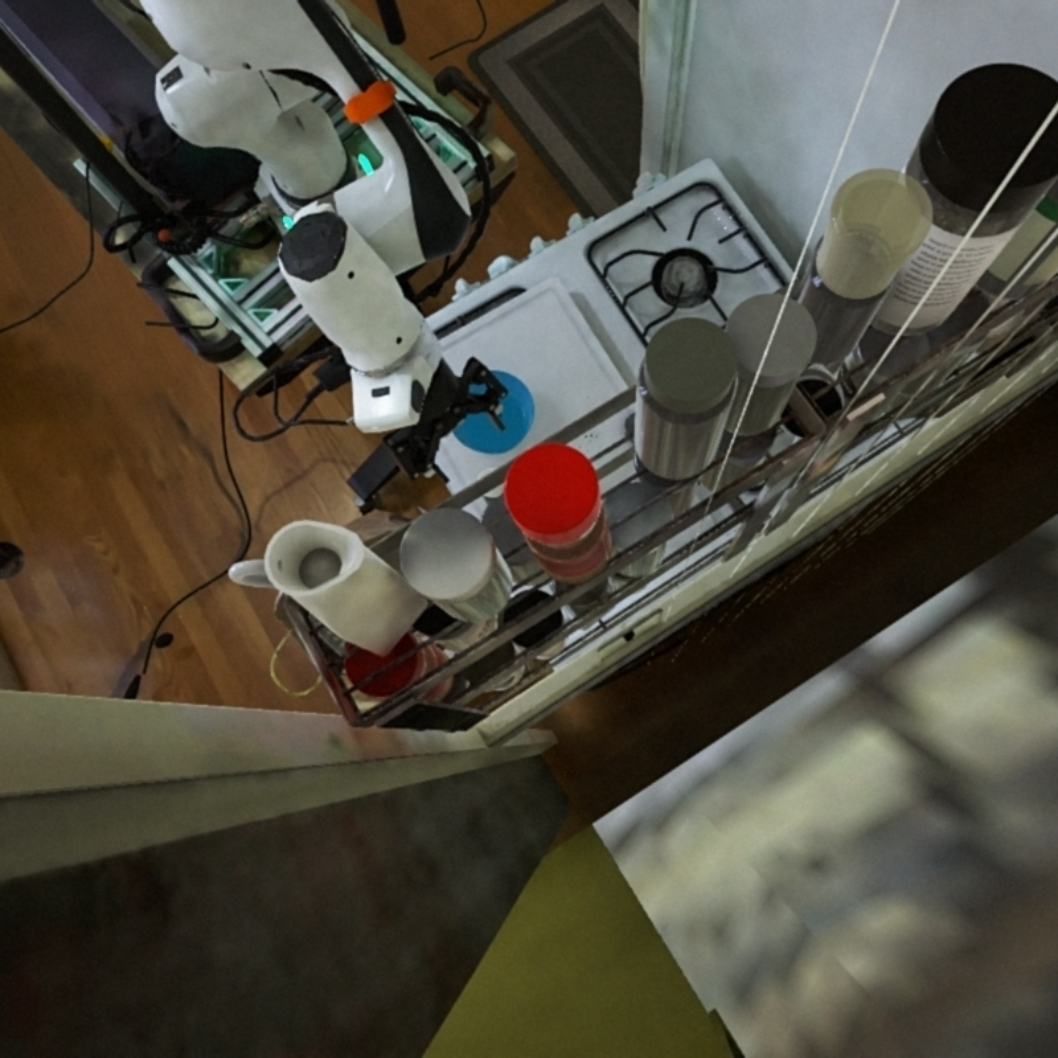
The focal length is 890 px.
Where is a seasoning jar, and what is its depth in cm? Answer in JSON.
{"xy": [450, 575], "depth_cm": 41.6}
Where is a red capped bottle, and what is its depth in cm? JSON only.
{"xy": [565, 503], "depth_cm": 39.7}
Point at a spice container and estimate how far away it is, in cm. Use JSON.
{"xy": [860, 241], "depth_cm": 40.4}
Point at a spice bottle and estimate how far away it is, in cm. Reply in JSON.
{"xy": [706, 380], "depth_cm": 40.5}
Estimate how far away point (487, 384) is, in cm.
102.9
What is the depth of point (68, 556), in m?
2.288
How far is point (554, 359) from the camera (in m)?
1.278
